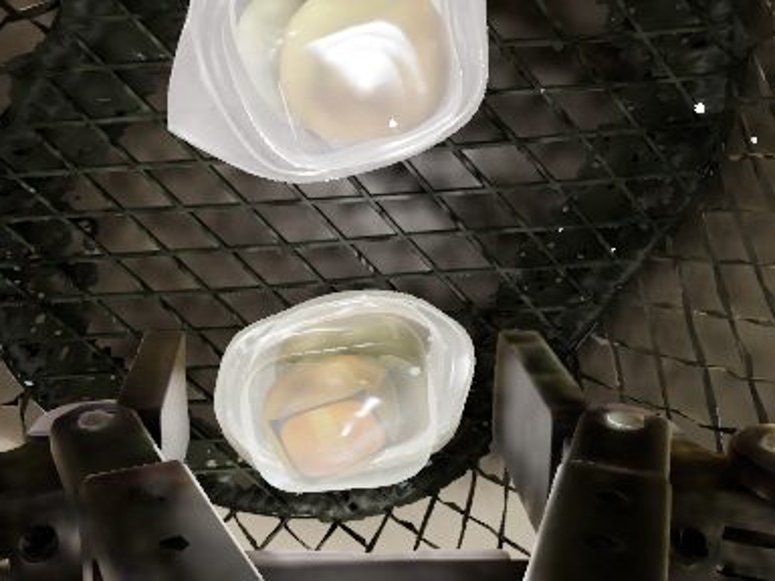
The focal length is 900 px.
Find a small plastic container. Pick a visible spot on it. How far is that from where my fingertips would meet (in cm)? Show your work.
Where the fingertips would meet: pixel (338, 375), depth ≈ 16.9 cm
Small plastic container: pixel (283, 372), depth ≈ 14.6 cm
Forward = object depth - fingertip depth = 14.6 - 16.9 = -2.3 cm
Right of the fingertips ≈ -1.0 cm
Down from the fingertips ≈ -0.3 cm
Distance = √(forward² + right² + down²) = √((-2.3)² + (-1.0)² + (-0.3)²) = 2.5 cm
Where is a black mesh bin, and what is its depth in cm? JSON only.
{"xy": [67, 95], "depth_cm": 15.1}
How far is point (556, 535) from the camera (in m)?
0.085
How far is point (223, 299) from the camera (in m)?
0.170
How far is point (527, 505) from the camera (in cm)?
14.1
